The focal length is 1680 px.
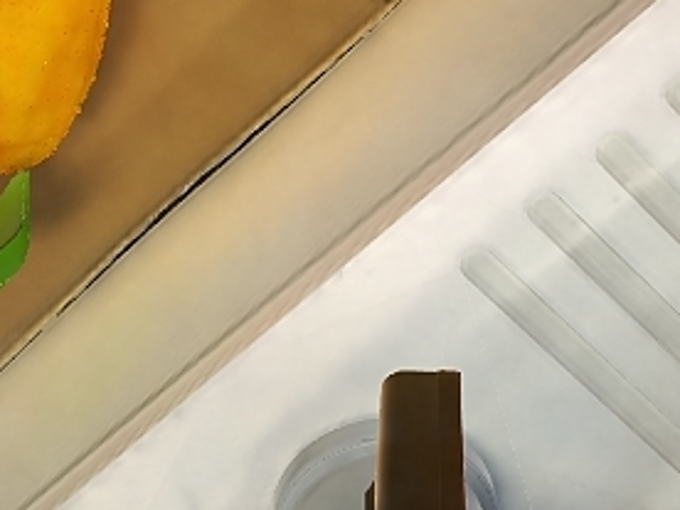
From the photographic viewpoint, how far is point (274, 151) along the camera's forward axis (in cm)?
41.8

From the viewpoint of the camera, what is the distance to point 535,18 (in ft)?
1.167

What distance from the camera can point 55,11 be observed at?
371 mm

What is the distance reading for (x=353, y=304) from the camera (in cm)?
34.8

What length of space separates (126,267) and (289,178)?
64mm

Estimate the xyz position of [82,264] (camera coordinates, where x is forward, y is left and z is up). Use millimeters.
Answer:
(450, 68, -2)

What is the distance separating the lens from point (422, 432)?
14.5 centimetres

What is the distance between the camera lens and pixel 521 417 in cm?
36.5

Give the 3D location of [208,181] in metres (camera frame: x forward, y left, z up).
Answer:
(0.439, 0.034, 0.019)

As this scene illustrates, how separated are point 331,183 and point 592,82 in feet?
0.249

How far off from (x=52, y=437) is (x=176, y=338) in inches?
1.63

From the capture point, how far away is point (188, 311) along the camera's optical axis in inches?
15.39

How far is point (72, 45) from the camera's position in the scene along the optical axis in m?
0.377

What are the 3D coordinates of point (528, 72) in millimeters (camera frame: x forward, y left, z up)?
(341, -39, 37)

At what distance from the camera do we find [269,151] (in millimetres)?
420
